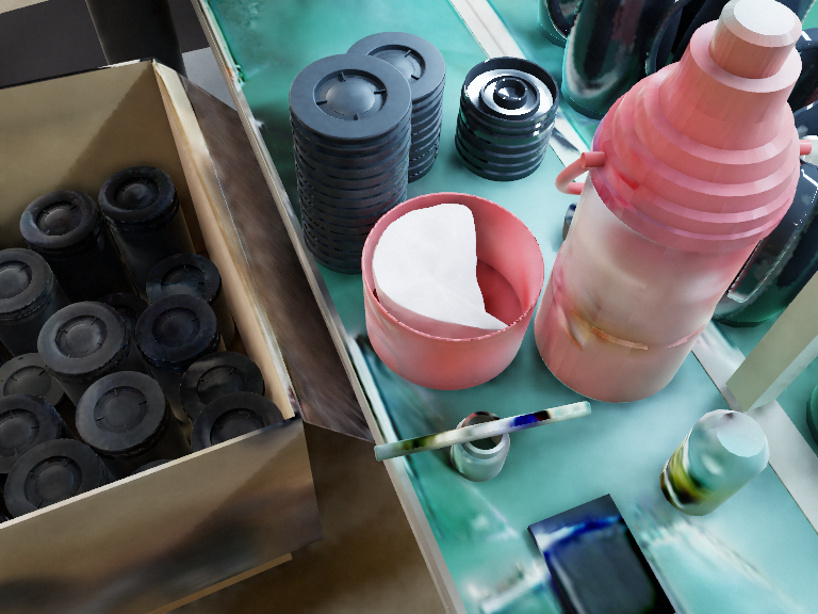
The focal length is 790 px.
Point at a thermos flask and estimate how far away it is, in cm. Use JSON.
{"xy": [668, 237], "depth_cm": 57.0}
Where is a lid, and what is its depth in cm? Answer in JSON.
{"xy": [327, 97], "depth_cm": 72.1}
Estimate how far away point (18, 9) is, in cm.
214.6
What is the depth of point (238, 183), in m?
1.049
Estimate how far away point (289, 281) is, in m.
0.998
